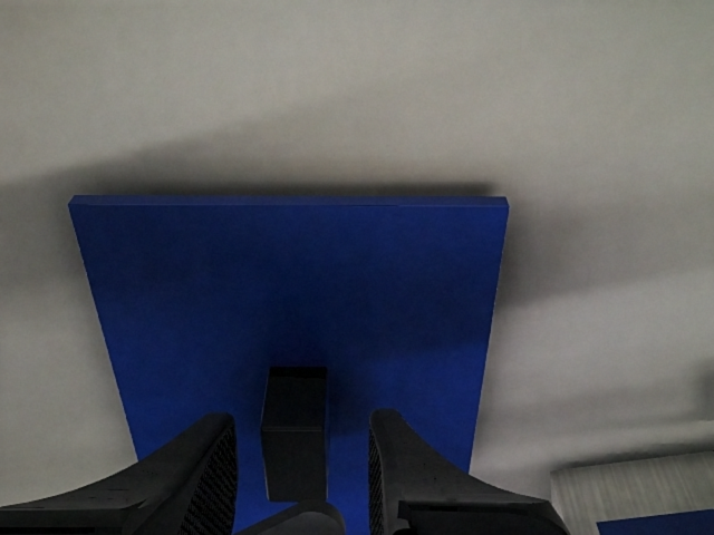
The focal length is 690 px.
Q: Depth to the spot at pixel column 385, row 168, please. I need it in inches.
A: 5.6
Q: Depth to the spot at pixel column 663, row 23, please. I need it in inches.
A: 4.9
Q: Depth to the spot at pixel column 114, row 318, please. I need it in inches.
A: 6.0
Q: Depth to the spot at pixel column 582, row 23, please. I need it in inches.
A: 4.9
Q: Depth to the spot at pixel column 424, row 23, please. I need it in inches.
A: 4.9
Q: Depth to the spot at pixel column 34, row 155, please. I need it in inches.
A: 5.5
